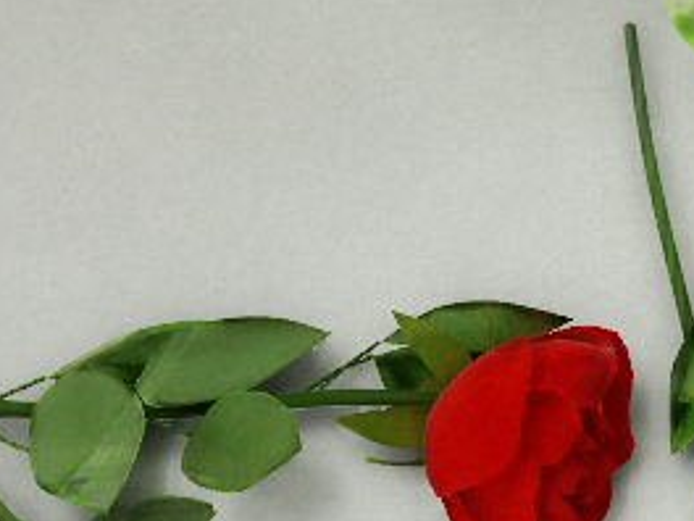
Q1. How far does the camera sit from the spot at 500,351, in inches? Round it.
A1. 21 in

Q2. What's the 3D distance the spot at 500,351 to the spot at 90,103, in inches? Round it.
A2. 8 in

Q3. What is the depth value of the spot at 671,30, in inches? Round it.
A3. 24 in

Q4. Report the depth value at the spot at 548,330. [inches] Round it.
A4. 22 in

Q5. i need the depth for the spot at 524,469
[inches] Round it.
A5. 20 in

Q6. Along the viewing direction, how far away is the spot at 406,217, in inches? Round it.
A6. 24 in

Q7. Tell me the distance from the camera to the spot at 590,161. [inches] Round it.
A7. 24 in

